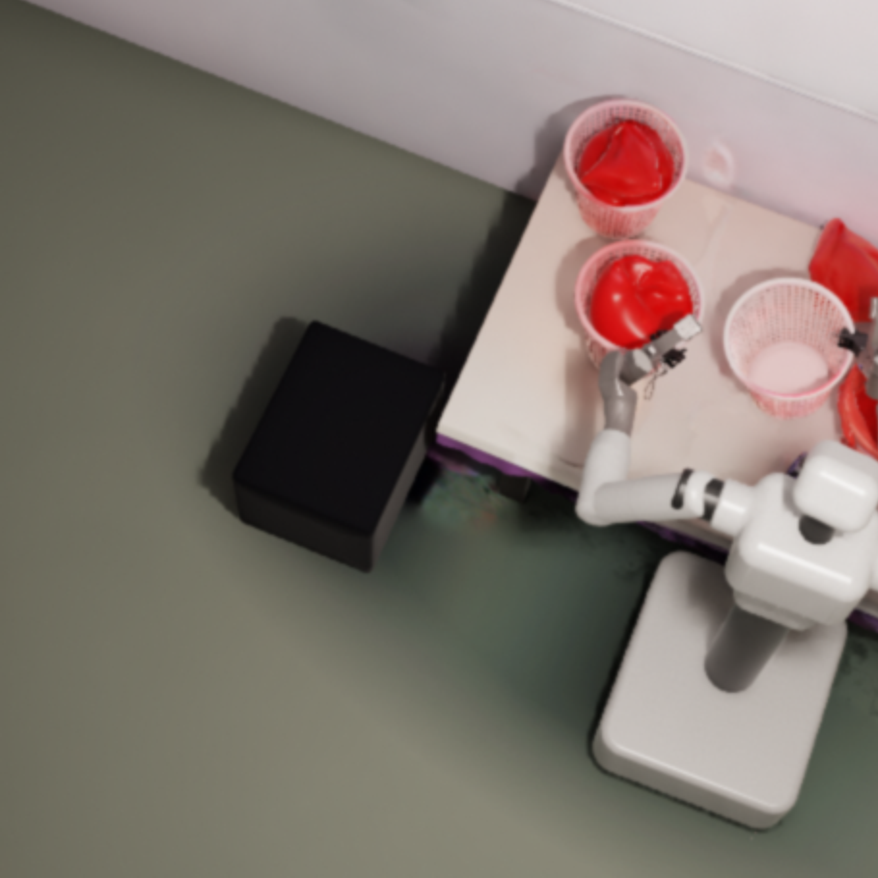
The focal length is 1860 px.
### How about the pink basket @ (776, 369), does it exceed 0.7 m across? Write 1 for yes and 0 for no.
0

